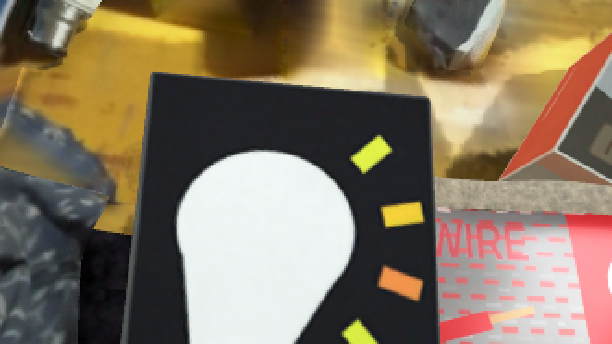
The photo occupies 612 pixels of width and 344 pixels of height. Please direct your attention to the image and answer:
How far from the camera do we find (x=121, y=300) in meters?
0.209

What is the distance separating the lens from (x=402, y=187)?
91 millimetres

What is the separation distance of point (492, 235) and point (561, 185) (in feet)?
0.123

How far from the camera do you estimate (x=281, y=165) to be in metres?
0.091

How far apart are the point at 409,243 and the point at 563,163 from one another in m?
0.149

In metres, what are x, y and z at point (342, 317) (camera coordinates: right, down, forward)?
(0.007, 0.027, 0.082)

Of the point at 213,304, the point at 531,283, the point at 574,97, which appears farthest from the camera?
the point at 574,97

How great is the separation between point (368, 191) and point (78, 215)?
0.164 m

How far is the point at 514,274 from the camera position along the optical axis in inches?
6.89

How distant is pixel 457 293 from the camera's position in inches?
6.73

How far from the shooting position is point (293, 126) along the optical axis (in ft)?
0.306

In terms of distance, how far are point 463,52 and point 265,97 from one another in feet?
0.613

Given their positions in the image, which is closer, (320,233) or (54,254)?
(320,233)

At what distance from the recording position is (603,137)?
0.662 feet

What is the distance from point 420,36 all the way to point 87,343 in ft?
0.776

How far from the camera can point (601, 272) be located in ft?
0.585

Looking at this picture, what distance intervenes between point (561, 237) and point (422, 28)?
0.450 feet

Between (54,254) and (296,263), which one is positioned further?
(54,254)

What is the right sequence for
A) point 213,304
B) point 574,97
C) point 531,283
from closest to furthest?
1. point 213,304
2. point 531,283
3. point 574,97

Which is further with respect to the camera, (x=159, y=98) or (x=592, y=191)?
(x=592, y=191)

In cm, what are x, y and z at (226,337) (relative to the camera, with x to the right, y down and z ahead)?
(-1.5, 3.1, 8.0)

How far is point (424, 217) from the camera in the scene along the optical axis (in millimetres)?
89

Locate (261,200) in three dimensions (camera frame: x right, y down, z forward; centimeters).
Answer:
(-0.9, 0.6, 8.8)
